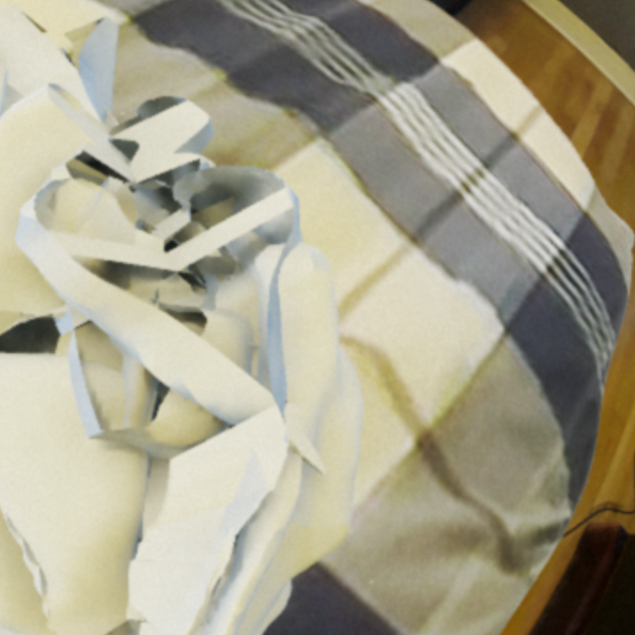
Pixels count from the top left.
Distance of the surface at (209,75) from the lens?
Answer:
29.0 centimeters.
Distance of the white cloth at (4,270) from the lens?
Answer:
10.0 centimeters.
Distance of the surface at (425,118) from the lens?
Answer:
34.5 centimeters.
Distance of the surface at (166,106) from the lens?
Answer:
15.6 centimeters.
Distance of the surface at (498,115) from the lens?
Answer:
38.0 centimeters.
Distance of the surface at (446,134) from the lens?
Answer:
34.9 centimeters.
